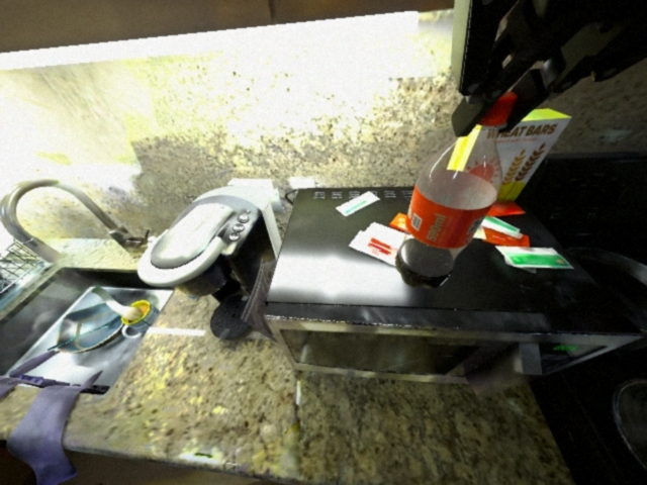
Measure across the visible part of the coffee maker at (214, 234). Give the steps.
Actual size ≈ 22.8 cm
Edges: (197, 296), (225, 195)
Size in pixels = √((225 - 197)² + (296 - 195)²) = 105 px
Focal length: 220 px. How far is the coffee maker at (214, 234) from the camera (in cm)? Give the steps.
Depth = focal length × actual size / size in pixels = 220 × 22.8 / 105 = 47.8 cm
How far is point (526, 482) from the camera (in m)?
0.374
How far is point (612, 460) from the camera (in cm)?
34.4
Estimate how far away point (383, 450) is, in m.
0.415
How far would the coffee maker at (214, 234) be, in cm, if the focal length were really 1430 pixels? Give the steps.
Depth = focal length × actual size / size in pixels = 1430 × 22.8 / 105 = 310.5 cm
